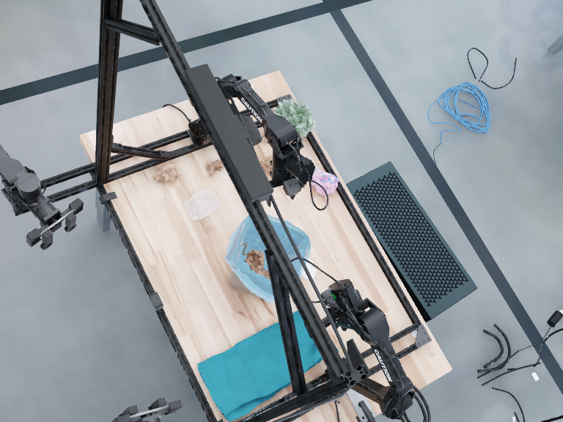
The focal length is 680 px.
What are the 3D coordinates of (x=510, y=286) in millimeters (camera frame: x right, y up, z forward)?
(1114, -369, 3292)

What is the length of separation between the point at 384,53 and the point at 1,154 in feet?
7.583

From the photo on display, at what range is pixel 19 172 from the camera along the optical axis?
5.931 ft

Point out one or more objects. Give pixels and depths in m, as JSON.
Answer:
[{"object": "folded teal sheet", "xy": [251, 376], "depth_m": 2.025}, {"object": "light brown crumpled paper", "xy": [167, 173], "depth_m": 2.198}, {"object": "translucent sheet", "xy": [201, 205], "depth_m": 2.203}]

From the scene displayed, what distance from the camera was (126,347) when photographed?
2.717 m

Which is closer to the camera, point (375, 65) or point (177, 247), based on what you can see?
point (177, 247)

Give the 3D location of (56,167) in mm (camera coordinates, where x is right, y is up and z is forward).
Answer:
(-972, 189, 2930)

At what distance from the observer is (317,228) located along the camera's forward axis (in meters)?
2.288

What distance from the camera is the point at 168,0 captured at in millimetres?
3417

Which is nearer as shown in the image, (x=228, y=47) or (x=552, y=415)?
(x=552, y=415)

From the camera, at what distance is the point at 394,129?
3.473 m

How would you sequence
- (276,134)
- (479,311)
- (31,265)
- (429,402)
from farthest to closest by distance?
(479,311) > (429,402) > (31,265) > (276,134)

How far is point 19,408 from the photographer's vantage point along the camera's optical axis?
2533 millimetres

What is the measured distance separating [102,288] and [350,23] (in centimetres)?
194.8

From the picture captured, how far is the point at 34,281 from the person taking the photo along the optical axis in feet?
8.931

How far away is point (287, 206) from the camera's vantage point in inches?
90.19

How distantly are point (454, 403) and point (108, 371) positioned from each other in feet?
4.919

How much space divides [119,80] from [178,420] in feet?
5.118
